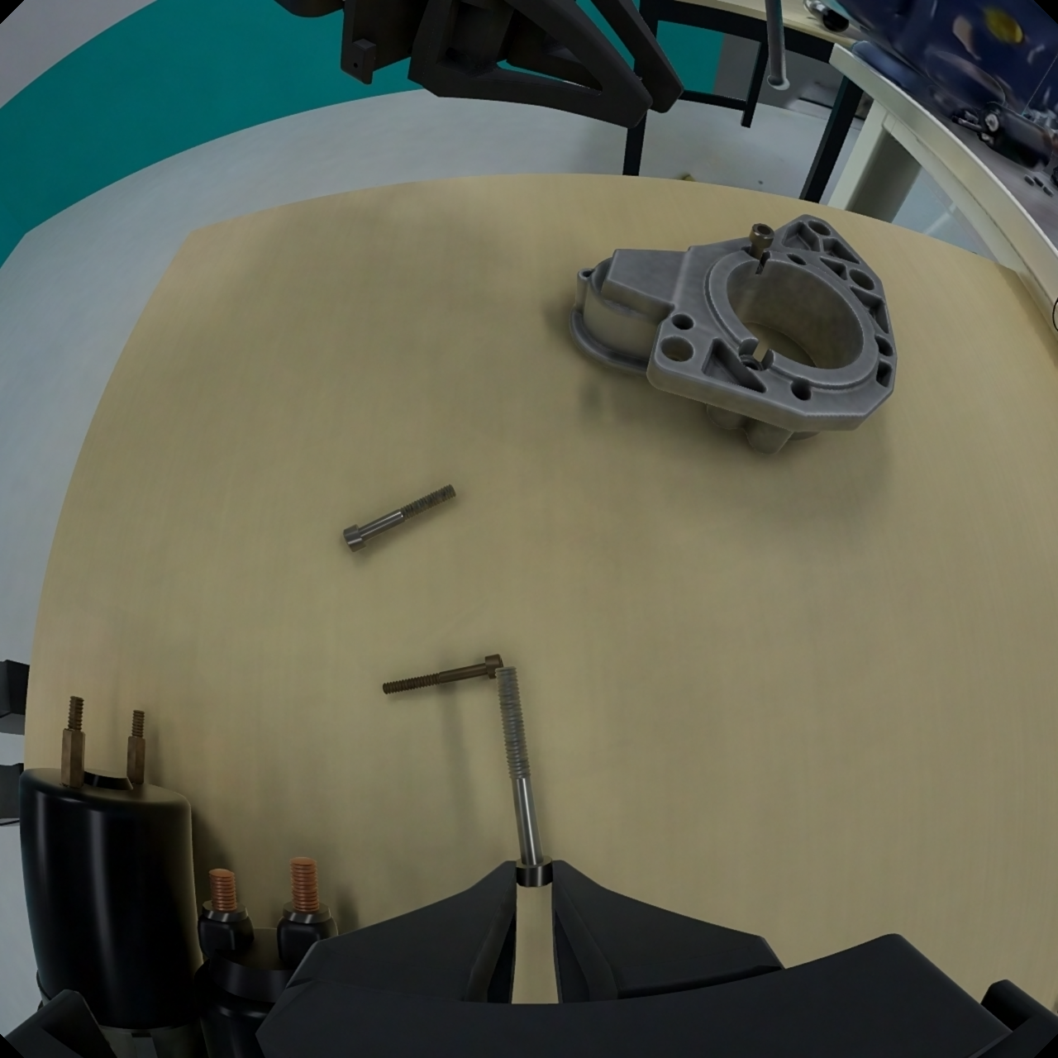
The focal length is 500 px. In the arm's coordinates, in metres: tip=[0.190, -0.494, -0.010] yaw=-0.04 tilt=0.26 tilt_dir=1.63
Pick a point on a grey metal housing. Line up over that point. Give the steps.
Grey metal housing: pixel (826, 293)
Going straight down, the gripper lands at: (535, 854)
Offset right in the picture ≈ 0.119 m
Offset up in the picture ≈ 0.190 m
Picture right, in the arm's axes = (cos(yaw), sin(yaw)) = (cos(-0.04), sin(-0.04)) = (0.999, -0.040)
Picture up, in the arm's axes = (-sin(yaw), cos(yaw)) = (0.040, 0.999)
Move = offset right * picture right + offset up * picture up = 0.119 * (0.999, -0.040) + 0.190 * (0.040, 0.999) = (0.126, 0.185) m
New position = tip + move = (0.190, -0.494) + (0.126, 0.185) = (0.316, -0.309) m
Length of the move = sqrt(0.126^2 + 0.185^2) = 0.224 m
Lined up already (within 0.02 m)? 0.224 >= 0.02, so no
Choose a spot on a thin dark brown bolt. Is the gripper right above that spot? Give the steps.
Thin dark brown bolt: pixel (474, 669)
Going straight down, the gripper lands at: (535, 854)
Offset right in the picture ≈ -0.017 m
Offset up in the picture ≈ 0.057 m
Picture right, in the arm's axes = (cos(yaw), sin(yaw)) = (cos(-0.04), sin(-0.04)) = (0.999, -0.040)
Picture up, in the arm's axes = (-sin(yaw), cos(yaw)) = (0.040, 0.999)
Move = offset right * picture right + offset up * picture up = -0.017 * (0.999, -0.040) + 0.057 * (0.040, 0.999) = (-0.015, 0.058) m
New position = tip + move = (0.190, -0.494) + (-0.015, 0.058) = (0.175, -0.436) m
Length of the move = sqrt((-0.015)^2 + 0.058^2) = 0.060 m
Lined up (within 0.02 m)? 0.060 >= 0.02, so no
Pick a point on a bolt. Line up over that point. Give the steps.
Bolt: pixel (390, 521)
Going straight down, the gripper lands at: (535, 854)
Offset right in the picture ≈ -0.047 m
Offset up in the picture ≈ 0.104 m
Picture right, in the arm's axes = (cos(yaw), sin(yaw)) = (cos(-0.04), sin(-0.04)) = (0.999, -0.040)
Picture up, in the arm's axes = (-sin(yaw), cos(yaw)) = (0.040, 0.999)
Move = offset right * picture right + offset up * picture up = -0.047 * (0.999, -0.040) + 0.104 * (0.040, 0.999) = (-0.043, 0.106) m
New position = tip + move = (0.190, -0.494) + (-0.043, 0.106) = (0.147, -0.388) m
Length of the move = sqrt((-0.043)^2 + 0.106^2) = 0.114 m
Lined up already (within 0.02 m)? 0.114 >= 0.02, so no
